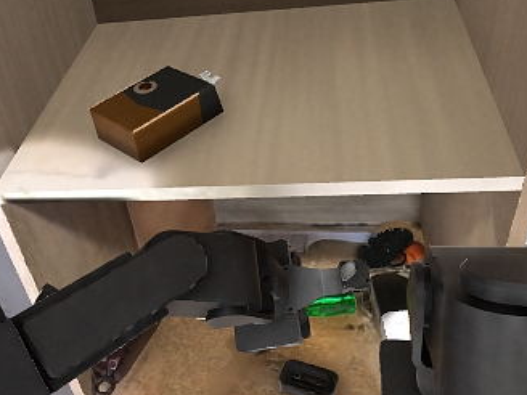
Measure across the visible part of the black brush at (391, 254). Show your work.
Real span ≈ 5.0 cm
Edge pixels: (386, 229), (394, 268)
Apparent span = √((394 - 386)² + (268 - 229)²) = 40 px
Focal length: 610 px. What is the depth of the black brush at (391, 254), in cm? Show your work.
Distance from the camera = focal length × real span / apparent span = 610 × 5.0 / 40 = 76.2 cm
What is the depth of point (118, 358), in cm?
65.4
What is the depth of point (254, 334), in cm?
58.6
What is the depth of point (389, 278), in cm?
70.7
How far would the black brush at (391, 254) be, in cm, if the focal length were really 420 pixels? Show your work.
Distance from the camera = focal length × real span / apparent span = 420 × 5.0 / 40 = 52.5 cm
